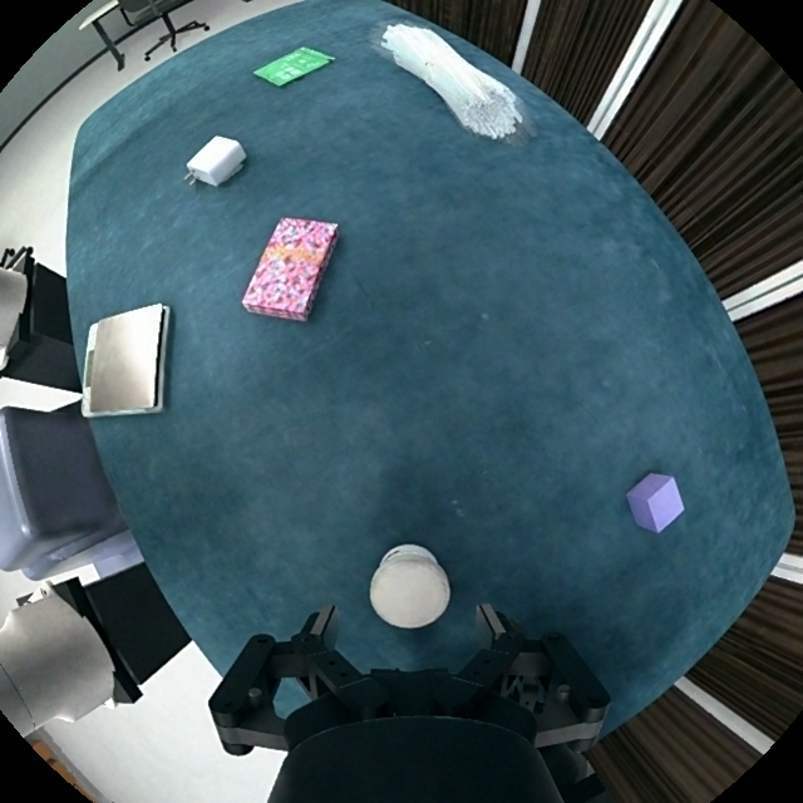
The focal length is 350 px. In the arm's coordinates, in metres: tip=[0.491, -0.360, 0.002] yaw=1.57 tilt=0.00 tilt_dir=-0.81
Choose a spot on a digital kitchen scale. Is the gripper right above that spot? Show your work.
Digital kitchen scale: pixel (118, 361)
Going straight down, the gripper lands at: (406, 594)
Offset right in the image ≈ -0.283 m
Offset up in the image ≈ 0.175 m
Image right, in the arm's axes = (cos(yaw), sin(yaw)) = (cos(1.57), sin(1.57)) = (0.001, 1.000)
Image up, in the arm's axes = (-sin(yaw), cos(yaw)) = (-1.000, 0.001)
Move = offset right · image right + offset up · image up = -0.283 · (0.001, 1.000) + 0.175 · (-1.000, 0.001) = (-0.175, -0.283) m
Target = tip + move = (0.491, -0.360) + (-0.175, -0.283) = (0.316, -0.643) m
Length of the move = √((-0.175)² + (-0.283)²) = 0.333 m
Lined up (within 0.02 m)? 0.333 ≥ 0.02, so no
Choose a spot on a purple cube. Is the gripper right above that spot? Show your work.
Purple cube: pixel (654, 510)
Going straight down, the gripper lands at: (406, 594)
Offset right in the image ≈ 0.211 m
Offset up in the image ≈ 0.039 m
Image right, in the arm's axes = (cos(yaw), sin(yaw)) = (cos(1.57), sin(1.57)) = (0.001, 1.000)
Image up, in the arm's axes = (-sin(yaw), cos(yaw)) = (-1.000, 0.001)
Move = offset right · image right + offset up · image up = 0.211 · (0.001, 1.000) + 0.039 · (-1.000, 0.001) = (-0.039, 0.211) m
Target = tip + move = (0.491, -0.360) + (-0.039, 0.211) = (0.452, -0.149) m
Length of the move = √((-0.039)² + 0.211²) = 0.215 m
Lined up (within 0.02 m)? 0.215 ≥ 0.02, so no
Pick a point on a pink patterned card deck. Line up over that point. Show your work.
Pink patterned card deck: pixel (301, 242)
Going straight down, the gripper lands at: (406, 594)
Offset right in the image ≈ -0.091 m
Offset up in the image ≈ 0.277 m
Image right, in the arm's axes = (cos(yaw), sin(yaw)) = (cos(1.57), sin(1.57)) = (0.001, 1.000)
Image up, in the arm's axes = (-sin(yaw), cos(yaw)) = (-1.000, 0.001)
Move = offset right · image right + offset up · image up = -0.091 · (0.001, 1.000) + 0.277 · (-1.000, 0.001) = (-0.277, -0.091) m
Target = tip + move = (0.491, -0.360) + (-0.277, -0.091) = (0.214, -0.451) m
Length of the move = √((-0.277)² + (-0.091)²) = 0.292 m
Lined up already (within 0.02 m)? 0.292 ≥ 0.02, so no
